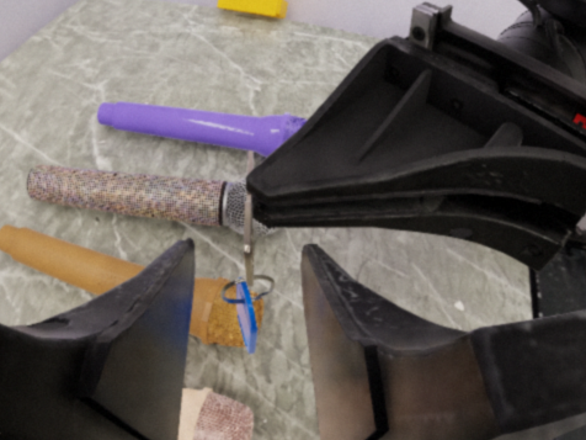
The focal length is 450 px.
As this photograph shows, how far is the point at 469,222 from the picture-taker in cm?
16.0

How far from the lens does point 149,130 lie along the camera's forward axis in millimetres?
433

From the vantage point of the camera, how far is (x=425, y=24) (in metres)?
0.156

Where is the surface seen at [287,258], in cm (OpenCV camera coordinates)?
(-0.5, 3.2, 37.7)

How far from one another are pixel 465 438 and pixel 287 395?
0.288 meters

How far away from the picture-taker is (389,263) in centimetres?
38.2

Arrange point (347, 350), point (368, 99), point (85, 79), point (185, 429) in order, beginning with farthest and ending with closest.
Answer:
point (85, 79) > point (185, 429) > point (368, 99) > point (347, 350)

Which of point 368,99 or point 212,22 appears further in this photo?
point 212,22

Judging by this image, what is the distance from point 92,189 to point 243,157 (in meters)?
0.155

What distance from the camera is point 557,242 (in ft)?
0.494

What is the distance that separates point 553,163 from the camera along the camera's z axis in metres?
0.129

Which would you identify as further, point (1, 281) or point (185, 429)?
point (1, 281)

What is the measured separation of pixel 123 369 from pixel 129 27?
0.646 m

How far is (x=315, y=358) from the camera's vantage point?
0.123 m

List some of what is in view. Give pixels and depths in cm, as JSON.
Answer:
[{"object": "golden-brown microphone", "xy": [22, 247], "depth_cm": 31.8}, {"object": "glittery microphone", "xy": [164, 202], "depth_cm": 35.7}, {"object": "purple microphone", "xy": [204, 130], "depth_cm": 42.3}, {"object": "blue keyring tag", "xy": [248, 321], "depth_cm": 15.3}]

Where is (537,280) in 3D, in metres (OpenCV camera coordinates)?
(0.229, 0.062, 0.378)

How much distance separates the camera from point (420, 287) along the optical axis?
1.210 feet

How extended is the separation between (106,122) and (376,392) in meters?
0.450
